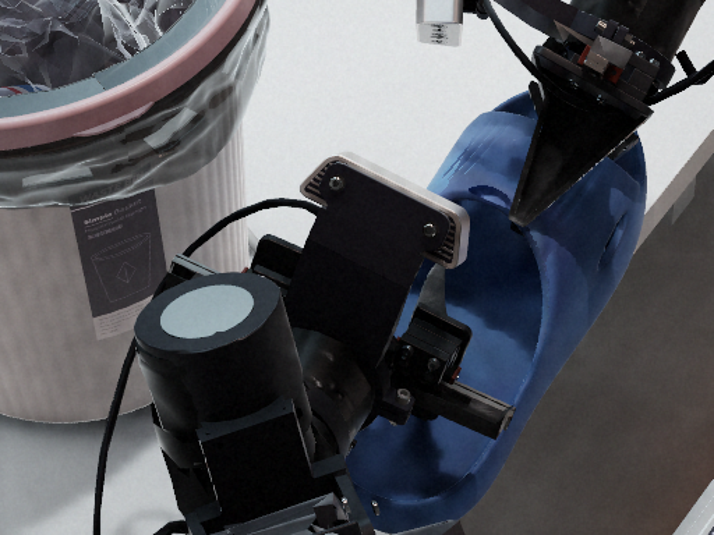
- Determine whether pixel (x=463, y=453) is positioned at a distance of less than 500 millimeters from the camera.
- nope
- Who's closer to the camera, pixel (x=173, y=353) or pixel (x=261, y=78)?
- pixel (x=173, y=353)
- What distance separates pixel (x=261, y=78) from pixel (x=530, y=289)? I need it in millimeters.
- roughly 317 millimeters
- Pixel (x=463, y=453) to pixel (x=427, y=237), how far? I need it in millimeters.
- roughly 146 millimeters
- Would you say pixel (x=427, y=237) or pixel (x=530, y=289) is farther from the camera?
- pixel (x=530, y=289)
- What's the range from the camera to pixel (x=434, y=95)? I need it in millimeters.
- roughly 1291 millimeters
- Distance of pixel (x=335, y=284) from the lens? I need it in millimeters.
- roughly 912 millimeters
